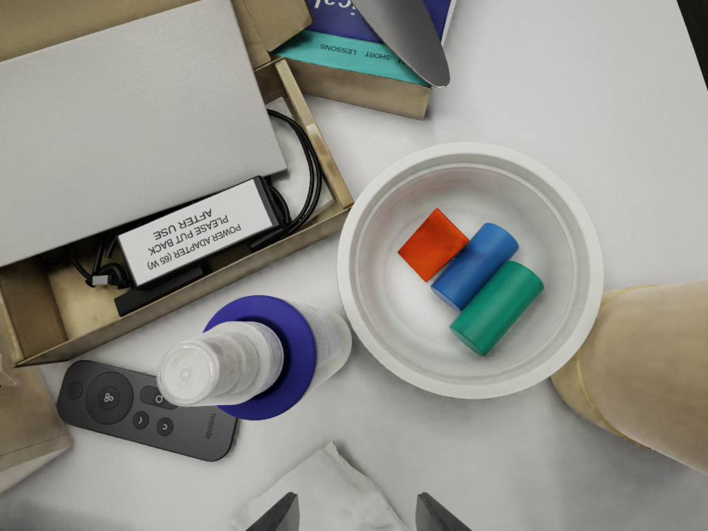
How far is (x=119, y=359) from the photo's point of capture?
0.310 m

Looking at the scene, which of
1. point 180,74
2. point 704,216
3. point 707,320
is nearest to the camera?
point 707,320

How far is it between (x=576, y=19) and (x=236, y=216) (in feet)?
1.016

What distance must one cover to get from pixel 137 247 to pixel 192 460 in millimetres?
163

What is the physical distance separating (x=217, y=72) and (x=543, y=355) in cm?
27.2

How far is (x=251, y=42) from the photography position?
10.79 inches

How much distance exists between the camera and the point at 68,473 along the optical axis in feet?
0.986

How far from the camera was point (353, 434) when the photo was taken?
0.284 meters

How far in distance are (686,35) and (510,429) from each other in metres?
0.329

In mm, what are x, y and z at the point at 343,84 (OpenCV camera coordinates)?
(-8, -137, 295)

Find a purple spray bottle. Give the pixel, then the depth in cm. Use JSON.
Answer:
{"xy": [317, 339], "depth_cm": 16.6}

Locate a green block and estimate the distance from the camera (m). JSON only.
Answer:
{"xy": [508, 284], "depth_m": 0.247}

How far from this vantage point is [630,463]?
26.4 cm

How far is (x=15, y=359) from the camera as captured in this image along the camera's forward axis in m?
0.270

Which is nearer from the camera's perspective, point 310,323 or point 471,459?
point 310,323

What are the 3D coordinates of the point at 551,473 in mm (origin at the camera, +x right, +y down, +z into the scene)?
(135, 142, 267)

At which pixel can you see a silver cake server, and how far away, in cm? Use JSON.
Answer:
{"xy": [395, 24], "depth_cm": 27.2}

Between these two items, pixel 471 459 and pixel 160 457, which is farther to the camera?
pixel 160 457

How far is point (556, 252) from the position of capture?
0.250m

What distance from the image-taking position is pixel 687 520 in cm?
25.5
